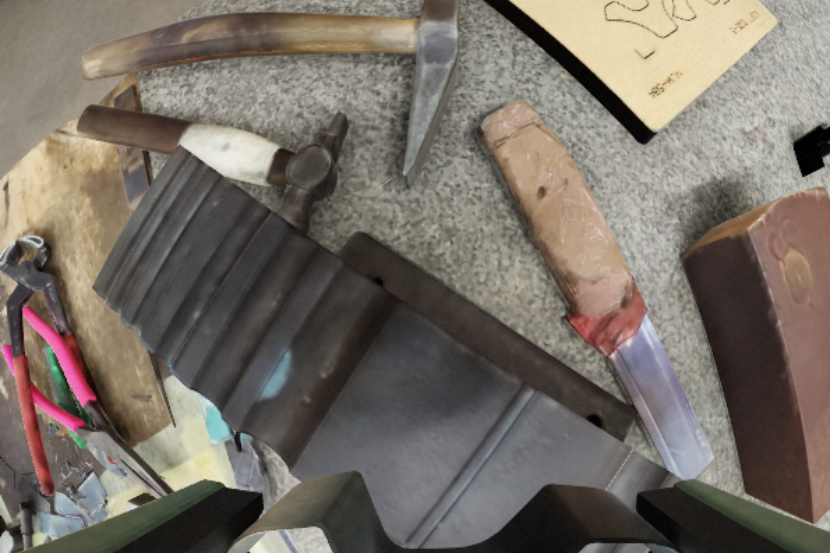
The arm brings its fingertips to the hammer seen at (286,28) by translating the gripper 0.097 m to the left, 0.218 m up and 0.122 m forward.
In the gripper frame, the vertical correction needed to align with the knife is 0.074 m up.
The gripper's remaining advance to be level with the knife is 0.129 m.
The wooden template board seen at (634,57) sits 0.264 m from the gripper's fingertips.
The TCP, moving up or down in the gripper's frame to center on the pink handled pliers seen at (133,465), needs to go 0.049 m down.
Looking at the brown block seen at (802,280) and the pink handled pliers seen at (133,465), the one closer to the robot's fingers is the brown block.
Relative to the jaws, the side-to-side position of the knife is 0.068 m to the right.
